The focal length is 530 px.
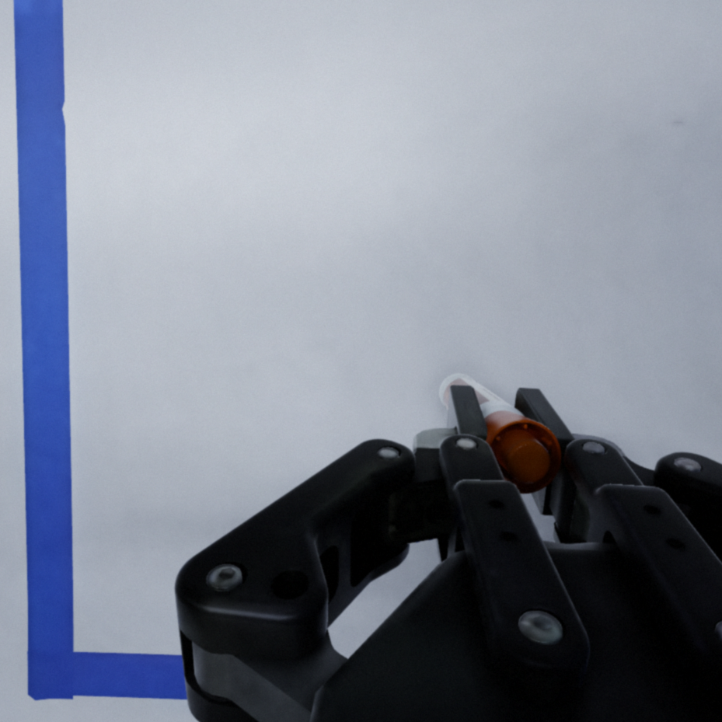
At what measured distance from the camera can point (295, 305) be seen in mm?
257

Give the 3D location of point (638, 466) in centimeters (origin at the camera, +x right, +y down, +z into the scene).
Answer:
(6.6, 2.5, 12.6)

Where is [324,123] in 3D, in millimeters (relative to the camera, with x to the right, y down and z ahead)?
(-17, -112, 249)

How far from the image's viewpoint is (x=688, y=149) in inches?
9.58

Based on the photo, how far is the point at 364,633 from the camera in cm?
26.9

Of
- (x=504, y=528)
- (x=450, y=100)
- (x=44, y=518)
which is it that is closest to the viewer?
(x=504, y=528)

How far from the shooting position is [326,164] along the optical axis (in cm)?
25.1

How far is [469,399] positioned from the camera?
0.155m

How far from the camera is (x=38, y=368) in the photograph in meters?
0.265

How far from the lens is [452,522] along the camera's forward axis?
0.343 ft

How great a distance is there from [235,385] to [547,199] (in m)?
0.174

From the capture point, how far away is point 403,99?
24.7 centimetres

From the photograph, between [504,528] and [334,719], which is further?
[504,528]

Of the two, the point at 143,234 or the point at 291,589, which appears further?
the point at 143,234

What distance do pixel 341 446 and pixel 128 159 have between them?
172 mm

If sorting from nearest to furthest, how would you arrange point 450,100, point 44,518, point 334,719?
point 334,719, point 450,100, point 44,518

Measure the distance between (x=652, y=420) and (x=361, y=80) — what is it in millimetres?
213

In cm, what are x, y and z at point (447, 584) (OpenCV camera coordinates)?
(1.4, 3.6, 8.5)

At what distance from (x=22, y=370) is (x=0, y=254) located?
5.7 cm

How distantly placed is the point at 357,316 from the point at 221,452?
3.76 inches

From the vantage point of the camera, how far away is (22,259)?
10.26 inches

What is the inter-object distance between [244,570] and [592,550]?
60 millimetres

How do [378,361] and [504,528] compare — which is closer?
[504,528]
